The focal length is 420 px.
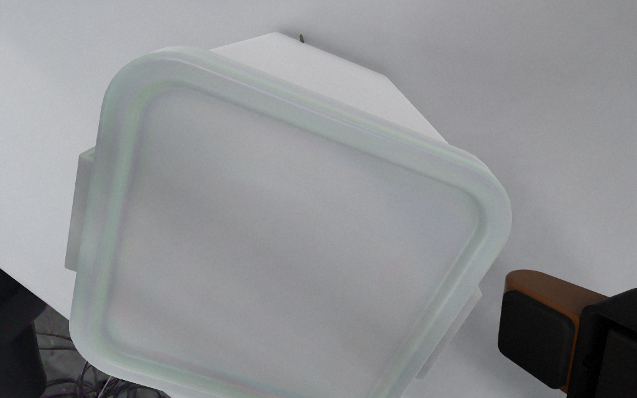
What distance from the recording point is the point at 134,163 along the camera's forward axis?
10.0 cm

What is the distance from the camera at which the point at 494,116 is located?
269 millimetres

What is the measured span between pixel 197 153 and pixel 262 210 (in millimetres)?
21

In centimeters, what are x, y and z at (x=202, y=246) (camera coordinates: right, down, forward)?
(-3.0, 1.2, 11.0)

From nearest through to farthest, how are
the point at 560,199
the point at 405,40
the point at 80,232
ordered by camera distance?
the point at 80,232
the point at 405,40
the point at 560,199

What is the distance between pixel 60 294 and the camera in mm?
346

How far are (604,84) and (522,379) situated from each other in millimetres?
253

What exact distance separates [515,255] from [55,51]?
34.1cm

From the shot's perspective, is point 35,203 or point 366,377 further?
point 35,203

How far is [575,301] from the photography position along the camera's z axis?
0.12 m

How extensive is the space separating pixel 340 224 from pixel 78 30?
240 millimetres

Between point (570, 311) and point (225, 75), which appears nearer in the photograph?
point (225, 75)

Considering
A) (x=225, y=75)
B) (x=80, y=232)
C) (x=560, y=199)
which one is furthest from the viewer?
(x=560, y=199)

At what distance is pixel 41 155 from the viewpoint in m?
0.29

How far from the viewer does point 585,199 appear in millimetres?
292

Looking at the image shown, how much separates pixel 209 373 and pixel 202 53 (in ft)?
0.31

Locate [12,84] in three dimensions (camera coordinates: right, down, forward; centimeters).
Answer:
(-19.8, -7.4, 27.2)

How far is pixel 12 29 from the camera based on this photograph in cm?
25.8

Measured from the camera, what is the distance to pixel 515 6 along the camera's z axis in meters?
0.24

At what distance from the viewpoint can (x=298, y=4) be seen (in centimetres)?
24.6

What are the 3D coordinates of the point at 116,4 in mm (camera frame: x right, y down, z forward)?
(-120, -115, 249)

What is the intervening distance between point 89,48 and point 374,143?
242 millimetres

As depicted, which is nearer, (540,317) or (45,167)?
(540,317)
